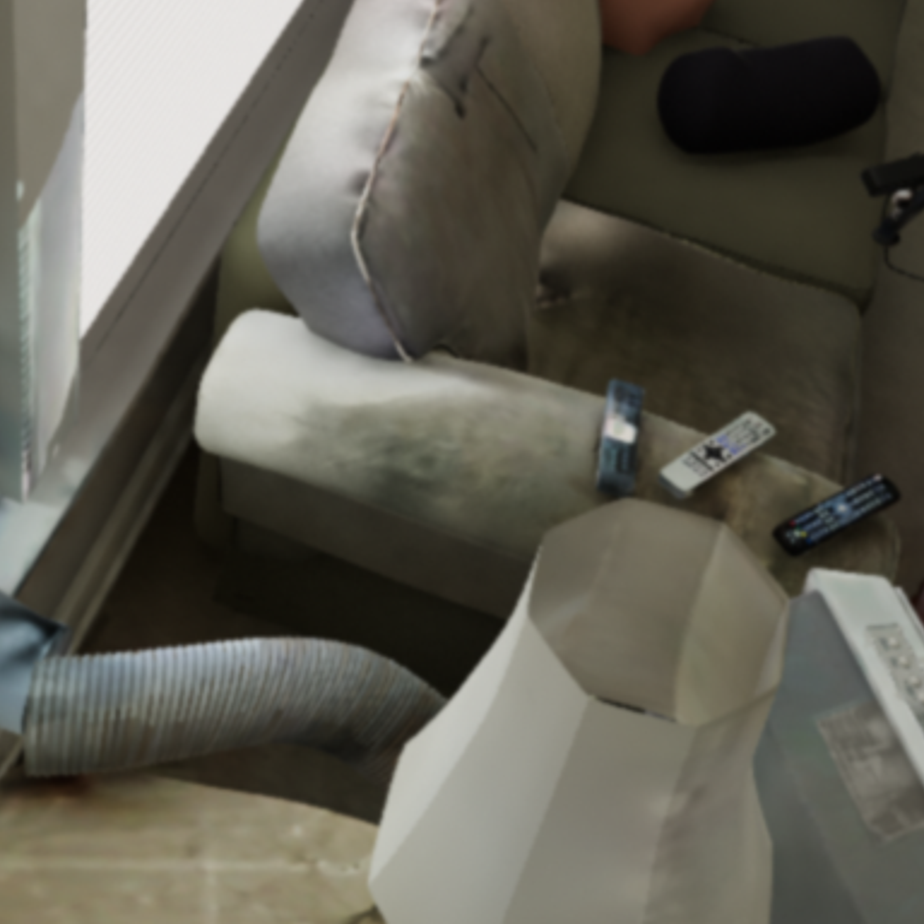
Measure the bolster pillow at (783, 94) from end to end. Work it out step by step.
Actual span ≈ 42.8 cm
Opposite edges: (656, 106), (880, 86)
Apparent span = √((880 - 656)² + (106 - 86)²) = 225 px
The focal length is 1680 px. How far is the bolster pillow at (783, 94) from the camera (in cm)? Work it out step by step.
Distance = focal length · actual span / apparent span = 1680 · 42.8 / 225 = 319.6 cm
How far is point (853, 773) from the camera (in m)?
1.798
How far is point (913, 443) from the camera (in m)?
3.291
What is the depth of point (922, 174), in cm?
215.1
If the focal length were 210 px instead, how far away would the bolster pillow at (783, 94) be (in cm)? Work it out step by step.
Distance = focal length · actual span / apparent span = 210 · 42.8 / 225 = 39.9 cm
